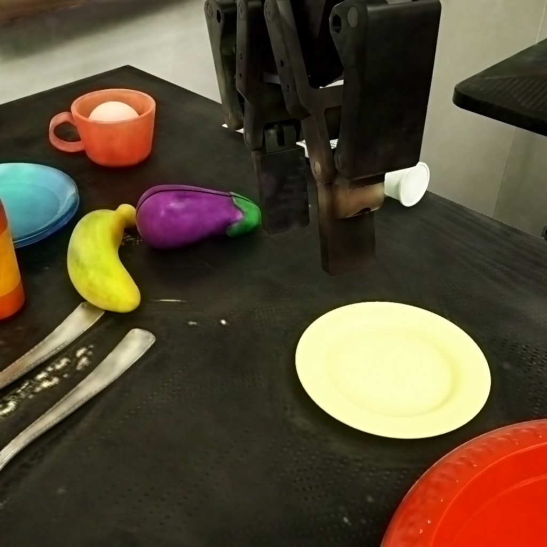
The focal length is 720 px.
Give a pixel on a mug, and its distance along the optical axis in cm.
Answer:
[132,149], 50.9 cm

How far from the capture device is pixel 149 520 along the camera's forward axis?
0.948ft

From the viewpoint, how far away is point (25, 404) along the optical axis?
0.337 m

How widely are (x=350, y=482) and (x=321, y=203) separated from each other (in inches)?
4.81

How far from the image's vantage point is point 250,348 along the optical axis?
373mm

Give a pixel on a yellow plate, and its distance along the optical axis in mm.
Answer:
(389,368), 360 mm

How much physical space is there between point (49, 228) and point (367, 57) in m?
0.289

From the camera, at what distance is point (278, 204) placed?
32.5 centimetres

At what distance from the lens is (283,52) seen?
0.829 ft

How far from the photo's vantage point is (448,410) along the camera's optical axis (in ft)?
1.089

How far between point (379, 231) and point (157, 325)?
0.536 feet

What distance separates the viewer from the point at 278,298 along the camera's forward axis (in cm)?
40.6

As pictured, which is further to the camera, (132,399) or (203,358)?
(203,358)

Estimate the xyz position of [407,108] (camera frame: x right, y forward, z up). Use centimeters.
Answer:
(4.3, 23.3, 5.3)

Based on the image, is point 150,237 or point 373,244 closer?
point 373,244

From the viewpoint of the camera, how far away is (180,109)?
60.9 cm

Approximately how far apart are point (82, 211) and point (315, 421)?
0.757ft

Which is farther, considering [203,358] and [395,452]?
[203,358]

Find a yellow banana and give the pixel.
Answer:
[86, 261]

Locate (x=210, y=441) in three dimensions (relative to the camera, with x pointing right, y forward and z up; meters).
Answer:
(-0.028, 0.322, -0.075)

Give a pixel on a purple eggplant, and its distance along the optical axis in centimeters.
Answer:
[216, 212], 43.0 centimeters

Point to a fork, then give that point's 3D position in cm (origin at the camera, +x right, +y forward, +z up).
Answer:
[131,354], at (-7.2, 36.5, -4.1)
